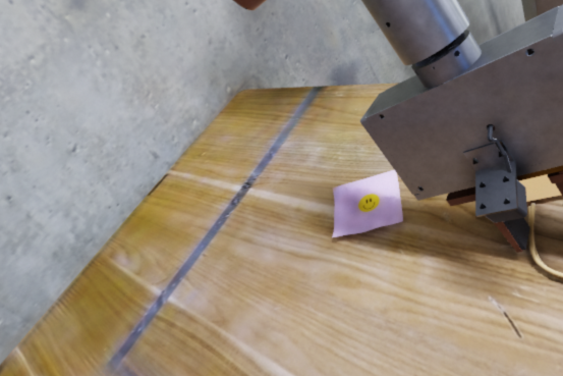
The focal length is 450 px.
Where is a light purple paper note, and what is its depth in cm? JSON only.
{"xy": [376, 208], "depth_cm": 47.4}
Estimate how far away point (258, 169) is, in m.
0.65
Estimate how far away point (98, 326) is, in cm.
58.7
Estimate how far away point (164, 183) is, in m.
0.77
